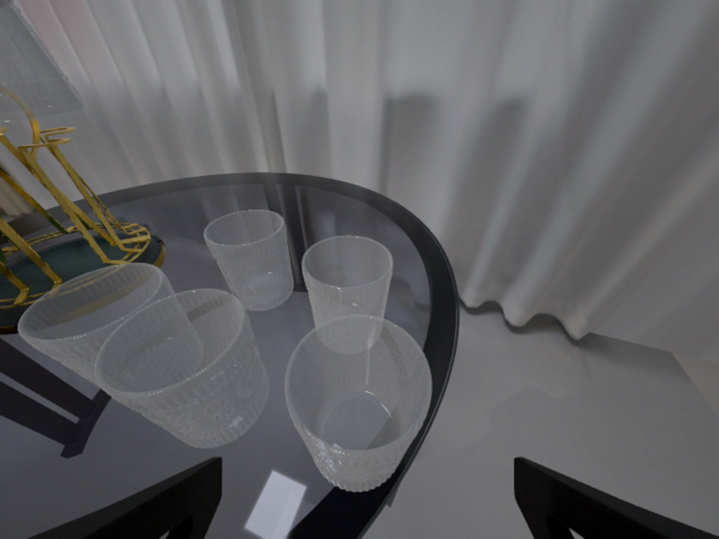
1. Would the gripper still be short of the clear glass seen at [378, 379] after advancing 5 centimetres in the direction it points?
yes
2. In the wrist camera image, what side-to-side and up-down translation aligns the tool tip with the gold cup rack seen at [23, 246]? Roughly is fine. Write numbers in words.
thirty-four centimetres to the left and nine centimetres up
3. do i go right to grab point [117, 261]?
no
4. What horizontal-and-vertical displacement aligns the gripper with point [58, 194]? Roughly is fine. Write numbers in words.
thirty-one centimetres to the left and fifteen centimetres up
5. How far must the end effector move forward until its tips are level with the gold cup rack? Roughly is fine. Write numbers in words.
sixteen centimetres
6. how far left-right is point [95, 212] relative to the hand
Roughly is fine. Write numbers in words.
thirty-two centimetres to the left
7. In the photo, does the clear glass seen at [378, 379] appear to the left of the hand?
no
